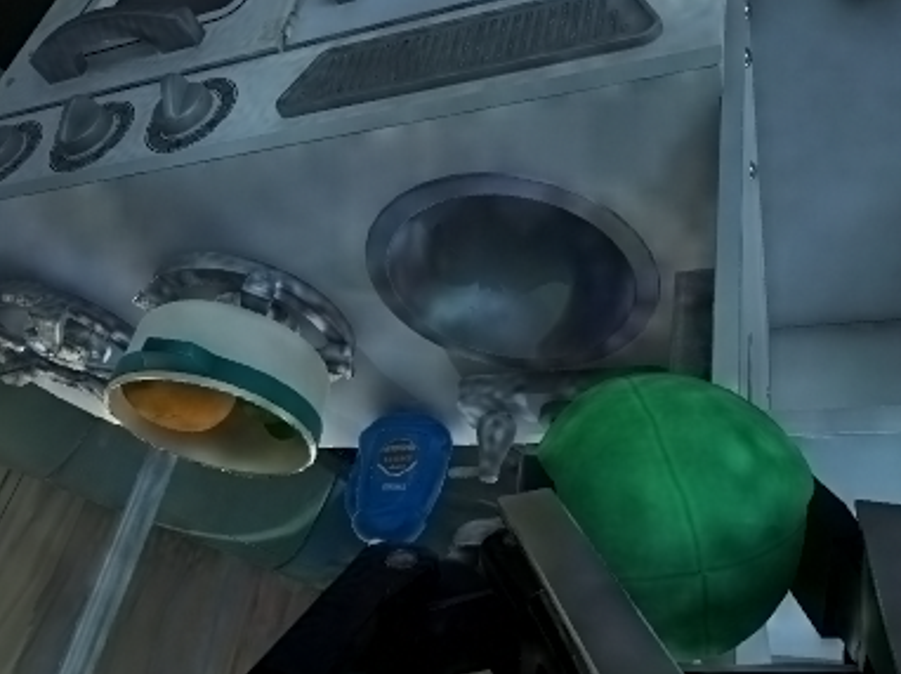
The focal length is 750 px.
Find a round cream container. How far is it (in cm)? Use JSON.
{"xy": [208, 340], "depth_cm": 41.6}
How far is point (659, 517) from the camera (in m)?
0.14
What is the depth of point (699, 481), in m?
0.14
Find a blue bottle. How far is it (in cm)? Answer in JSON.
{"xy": [399, 467], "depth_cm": 55.6}
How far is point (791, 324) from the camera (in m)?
0.55
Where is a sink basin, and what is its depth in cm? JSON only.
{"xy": [430, 269], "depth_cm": 47.1}
